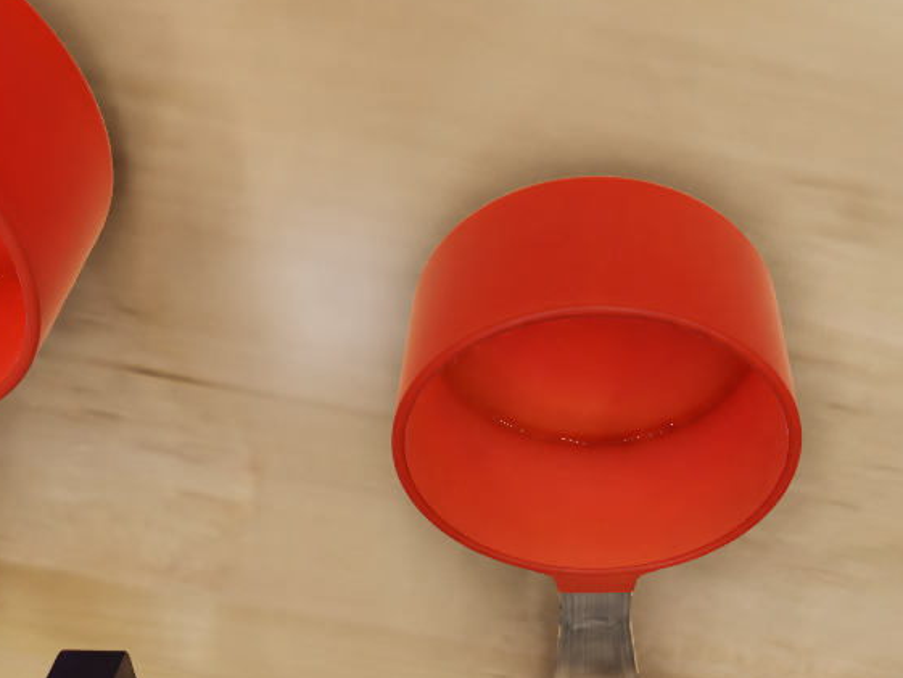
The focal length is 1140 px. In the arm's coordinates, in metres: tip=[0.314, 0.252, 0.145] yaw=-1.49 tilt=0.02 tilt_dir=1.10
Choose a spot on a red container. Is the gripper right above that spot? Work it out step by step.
Red container: at (535, 432)
Spot straight below the gripper: (549, 354)
Error right in the picture ≈ -0.003 m
Error up in the picture ≈ -0.020 m
Picture right, in the arm's axes = (cos(yaw), sin(yaw)) = (cos(-1.49), sin(-1.49)) = (0.081, -0.997)
Picture up, in the arm's axes = (-sin(yaw), cos(yaw)) = (0.997, 0.081)
Move = error right × picture right + error up × picture up = -0.003 × (0.081, -0.997) + (-0.020) × (0.997, 0.081) = (-0.020, 0.001) m
Target = tip + move = (0.314, 0.252) + (-0.020, 0.001) = (0.294, 0.253) m
Distance to move = √((-0.020)² + 0.001²) = 0.02002 m
Lined up (within 0.02 m)? 0.02002 ≥ 0.02, so no
